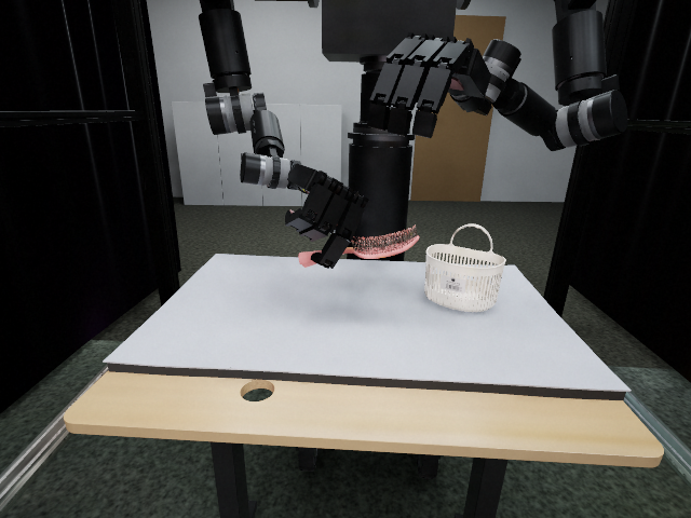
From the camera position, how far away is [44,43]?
1517 millimetres

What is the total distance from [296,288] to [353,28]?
597mm

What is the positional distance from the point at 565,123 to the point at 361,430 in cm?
84.2

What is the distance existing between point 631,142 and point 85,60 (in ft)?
8.408

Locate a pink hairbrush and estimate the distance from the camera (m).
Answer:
(365, 254), 0.680 m

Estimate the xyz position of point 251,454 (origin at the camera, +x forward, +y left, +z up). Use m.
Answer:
(1.289, 0.307, -0.639)

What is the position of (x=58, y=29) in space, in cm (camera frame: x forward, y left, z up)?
(155.0, 111.8, 89.5)

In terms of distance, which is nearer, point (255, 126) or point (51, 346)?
point (255, 126)

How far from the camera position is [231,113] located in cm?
104.9

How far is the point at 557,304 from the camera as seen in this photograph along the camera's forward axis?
6.757 ft

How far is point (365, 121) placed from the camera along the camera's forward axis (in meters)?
0.994

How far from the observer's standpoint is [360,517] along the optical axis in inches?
43.21

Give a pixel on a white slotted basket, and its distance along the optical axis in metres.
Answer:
(442, 285), 0.801 metres

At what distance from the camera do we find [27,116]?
1154mm

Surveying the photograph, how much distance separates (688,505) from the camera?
1148 mm

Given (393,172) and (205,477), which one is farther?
(205,477)

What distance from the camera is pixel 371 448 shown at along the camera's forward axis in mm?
517

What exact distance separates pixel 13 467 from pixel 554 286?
7.488 ft

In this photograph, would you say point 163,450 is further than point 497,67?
Yes
